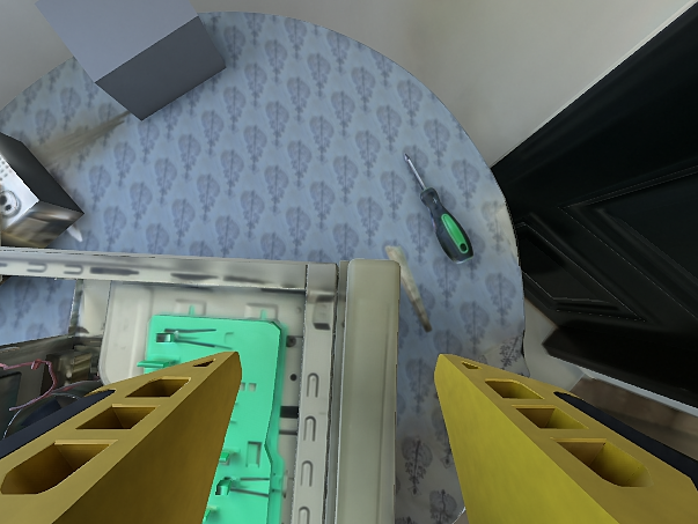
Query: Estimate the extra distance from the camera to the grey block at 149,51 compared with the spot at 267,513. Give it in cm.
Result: around 15.1 centimetres
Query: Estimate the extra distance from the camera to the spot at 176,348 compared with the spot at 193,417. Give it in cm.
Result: around 8.0 centimetres
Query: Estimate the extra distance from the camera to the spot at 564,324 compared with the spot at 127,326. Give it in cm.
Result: around 77.3 centimetres
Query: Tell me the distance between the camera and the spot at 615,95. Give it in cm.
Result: around 32.1 centimetres
